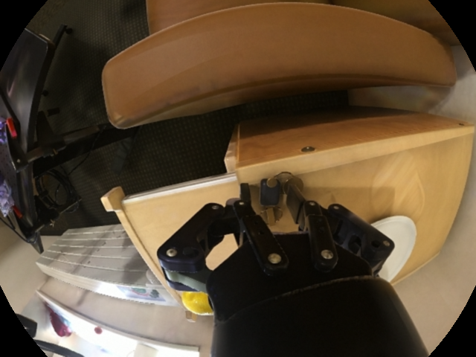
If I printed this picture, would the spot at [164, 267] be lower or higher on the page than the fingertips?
lower
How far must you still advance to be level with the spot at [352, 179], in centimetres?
1.3 cm
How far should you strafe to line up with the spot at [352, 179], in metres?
0.103 m to the right
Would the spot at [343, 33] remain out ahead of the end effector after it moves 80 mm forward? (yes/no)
no
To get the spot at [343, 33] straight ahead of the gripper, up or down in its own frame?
up
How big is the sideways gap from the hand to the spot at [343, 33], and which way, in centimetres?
10.0 cm to the right
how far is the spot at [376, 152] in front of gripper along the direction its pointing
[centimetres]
1.2 cm
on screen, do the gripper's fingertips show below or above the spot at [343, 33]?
below
